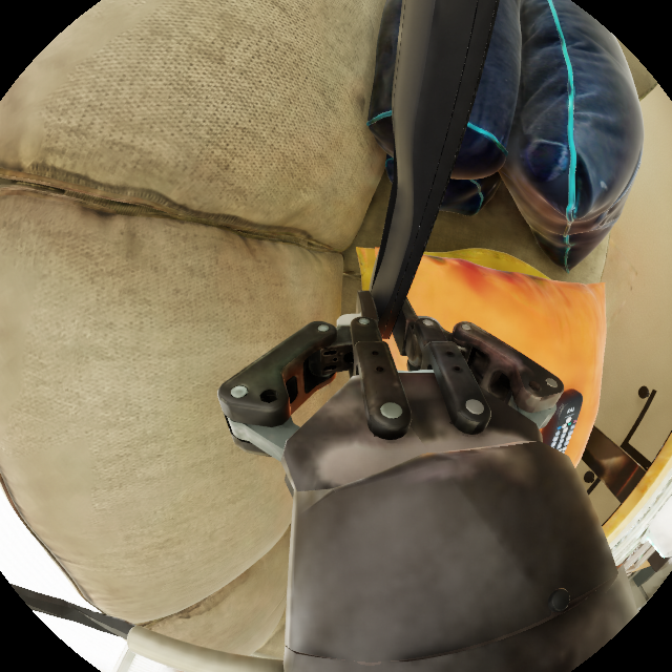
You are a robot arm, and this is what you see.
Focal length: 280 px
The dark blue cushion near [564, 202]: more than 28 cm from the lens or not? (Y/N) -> N.
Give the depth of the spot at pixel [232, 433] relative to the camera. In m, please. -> 0.092 m.
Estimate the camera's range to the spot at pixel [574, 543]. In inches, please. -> 0.9 in.
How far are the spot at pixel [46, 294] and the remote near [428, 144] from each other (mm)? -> 198 mm.
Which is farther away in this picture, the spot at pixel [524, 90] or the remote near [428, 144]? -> The spot at pixel [524, 90].
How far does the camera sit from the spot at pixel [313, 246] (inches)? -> 14.5 in.
